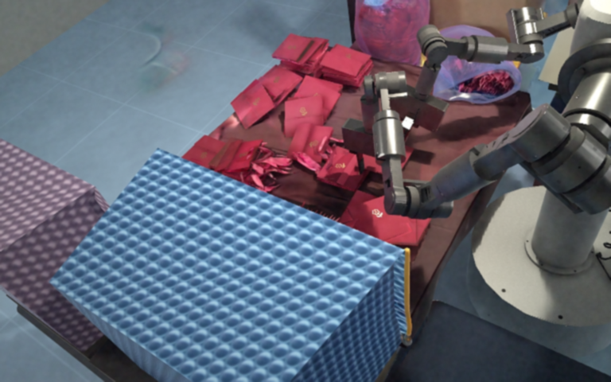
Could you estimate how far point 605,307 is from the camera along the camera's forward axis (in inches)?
55.16

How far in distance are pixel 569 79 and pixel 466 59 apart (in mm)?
477

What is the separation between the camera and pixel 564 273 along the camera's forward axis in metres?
1.47

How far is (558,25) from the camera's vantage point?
1.37 metres

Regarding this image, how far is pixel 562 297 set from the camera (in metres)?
1.44

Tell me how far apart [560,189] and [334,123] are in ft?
3.32

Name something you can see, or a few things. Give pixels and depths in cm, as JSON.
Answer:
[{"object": "pink bag", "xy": [314, 133], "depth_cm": 166.7}, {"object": "paper gift bag", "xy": [341, 161], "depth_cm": 157.9}]

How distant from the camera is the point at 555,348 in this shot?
1.50 meters

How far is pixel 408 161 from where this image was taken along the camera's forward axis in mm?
1554

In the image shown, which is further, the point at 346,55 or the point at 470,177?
the point at 346,55

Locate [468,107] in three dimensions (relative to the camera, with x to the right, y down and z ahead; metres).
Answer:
(0.539, -0.275, 1.666)

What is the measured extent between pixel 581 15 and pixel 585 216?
1.956 feet

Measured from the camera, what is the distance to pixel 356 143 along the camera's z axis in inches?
55.30

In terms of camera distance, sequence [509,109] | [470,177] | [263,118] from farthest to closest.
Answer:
[263,118] > [509,109] > [470,177]

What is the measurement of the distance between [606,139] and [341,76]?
111.6 cm

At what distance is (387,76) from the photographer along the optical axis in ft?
4.02

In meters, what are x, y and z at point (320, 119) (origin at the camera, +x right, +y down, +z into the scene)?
(0.049, -0.239, 1.686)

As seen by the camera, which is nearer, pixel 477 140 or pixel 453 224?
pixel 453 224
